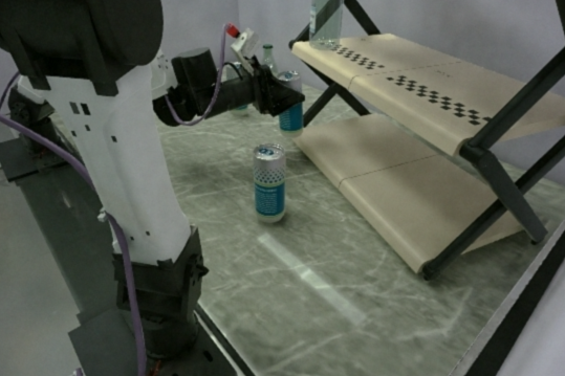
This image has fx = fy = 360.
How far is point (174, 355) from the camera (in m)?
0.42
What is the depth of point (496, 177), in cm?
42.5
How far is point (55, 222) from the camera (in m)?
0.62
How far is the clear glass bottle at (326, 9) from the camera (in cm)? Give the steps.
Actual size ≈ 5.8 cm
Edges: (311, 9), (342, 10)
Size in pixels = sqrt((342 - 311)^2 + (10 - 9)^2) = 31 px
Distance from the camera = focal length * actual size / size in pixels = 360 * 5.8 / 31 = 67.4 cm
